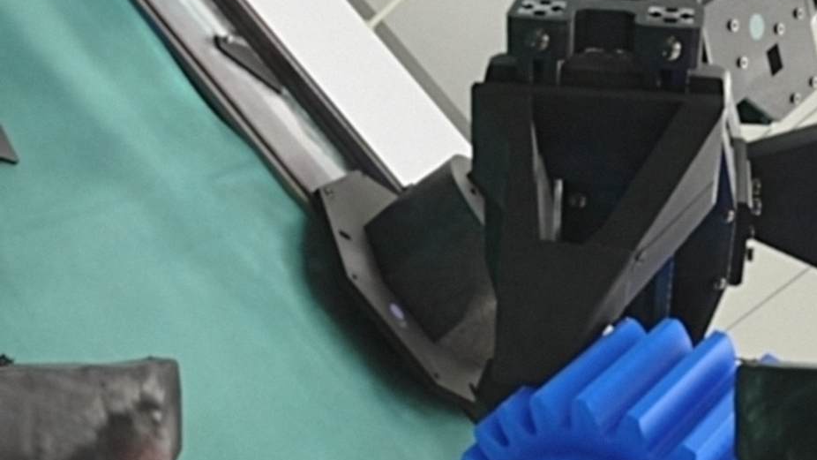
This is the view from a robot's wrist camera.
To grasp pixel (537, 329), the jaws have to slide right.
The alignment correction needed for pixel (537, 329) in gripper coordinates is 1.6 cm right and 1.7 cm down.
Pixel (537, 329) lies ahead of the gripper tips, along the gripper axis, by 6.2 cm.
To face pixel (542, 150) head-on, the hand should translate 2.1 cm right and 0.6 cm up.
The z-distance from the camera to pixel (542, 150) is 23.7 cm.
